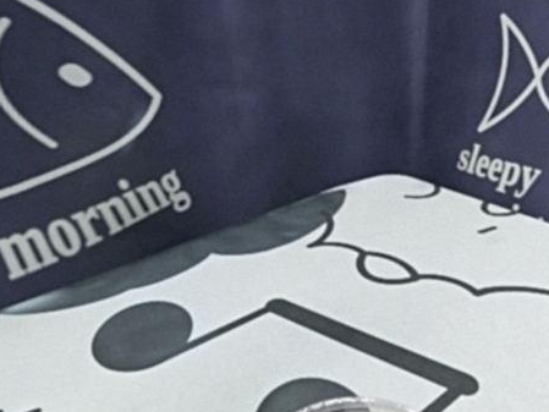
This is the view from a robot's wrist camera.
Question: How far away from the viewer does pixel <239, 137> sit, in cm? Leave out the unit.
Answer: 44.5

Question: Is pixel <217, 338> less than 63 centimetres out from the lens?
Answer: yes

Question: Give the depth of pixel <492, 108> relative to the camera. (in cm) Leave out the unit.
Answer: 39.3

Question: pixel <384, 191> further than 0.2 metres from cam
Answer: yes

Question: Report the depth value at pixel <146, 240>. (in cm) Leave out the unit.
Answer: 41.6

